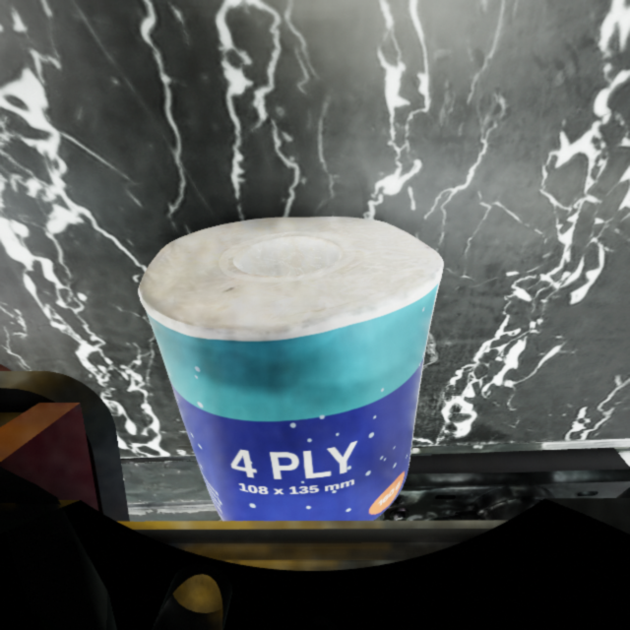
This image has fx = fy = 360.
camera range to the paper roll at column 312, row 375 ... 10.6 centimetres.
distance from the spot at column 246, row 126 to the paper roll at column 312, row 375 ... 11.7 centimetres.
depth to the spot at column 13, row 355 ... 22.6 centimetres.
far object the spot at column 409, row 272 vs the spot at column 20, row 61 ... The spot at column 20, row 61.
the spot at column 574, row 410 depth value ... 26.2 centimetres.
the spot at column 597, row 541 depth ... 1.4 centimetres.
